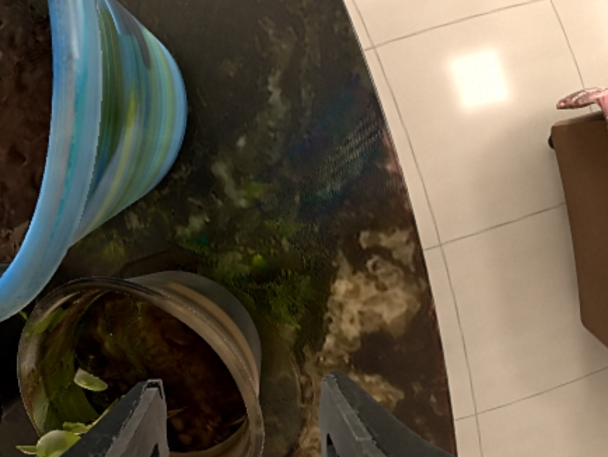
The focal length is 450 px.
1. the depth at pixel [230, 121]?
I'd estimate 8.2in.
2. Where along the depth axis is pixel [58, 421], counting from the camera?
Close to 7.1in.
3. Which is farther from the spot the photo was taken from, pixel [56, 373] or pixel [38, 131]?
The farther one is pixel [56, 373].
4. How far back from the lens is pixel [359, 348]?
Its depth is about 8.6in.
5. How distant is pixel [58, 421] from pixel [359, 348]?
It's about 6.1in.
